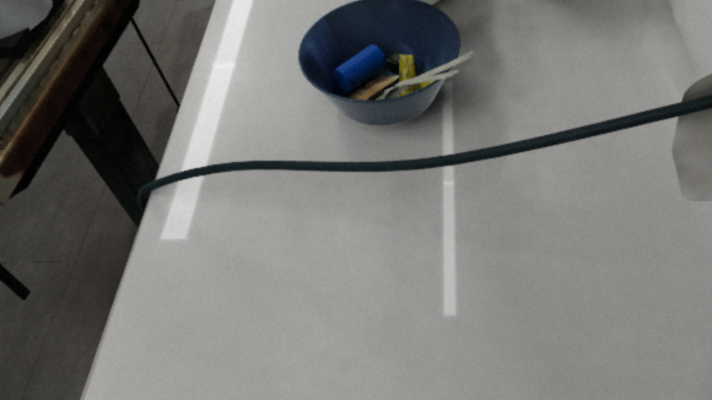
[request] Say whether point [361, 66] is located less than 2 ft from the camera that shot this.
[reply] no
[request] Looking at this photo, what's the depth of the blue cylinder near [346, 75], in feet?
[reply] around 2.4 ft
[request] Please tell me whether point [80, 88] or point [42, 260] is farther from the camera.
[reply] point [42, 260]
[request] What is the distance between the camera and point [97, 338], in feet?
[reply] around 5.3 ft
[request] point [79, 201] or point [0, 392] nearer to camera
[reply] point [0, 392]
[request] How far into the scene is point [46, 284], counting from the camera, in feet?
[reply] around 5.7 ft
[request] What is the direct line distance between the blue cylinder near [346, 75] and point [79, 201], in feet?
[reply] around 4.7 ft
